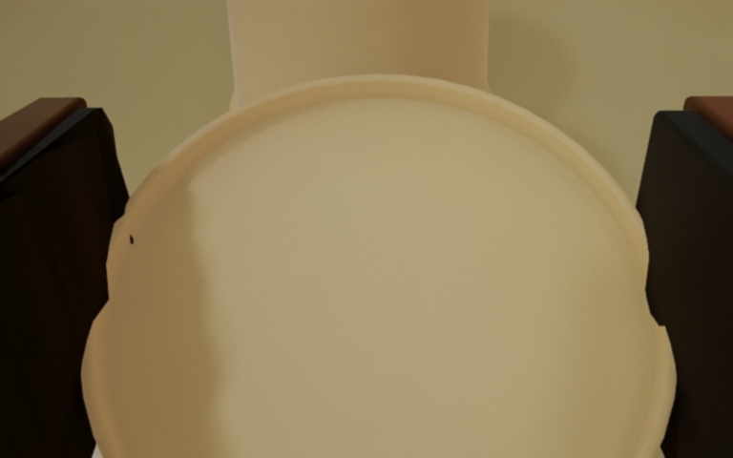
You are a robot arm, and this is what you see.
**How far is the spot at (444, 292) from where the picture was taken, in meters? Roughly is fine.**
Approximately 0.06 meters.

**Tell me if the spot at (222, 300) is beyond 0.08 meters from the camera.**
No.

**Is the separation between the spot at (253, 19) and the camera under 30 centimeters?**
Yes.

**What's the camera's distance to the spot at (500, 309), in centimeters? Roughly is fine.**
6 centimeters.

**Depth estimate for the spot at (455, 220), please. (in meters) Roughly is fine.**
That's 0.07 meters.

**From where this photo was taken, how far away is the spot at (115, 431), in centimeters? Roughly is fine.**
The spot at (115, 431) sits about 5 centimeters away.

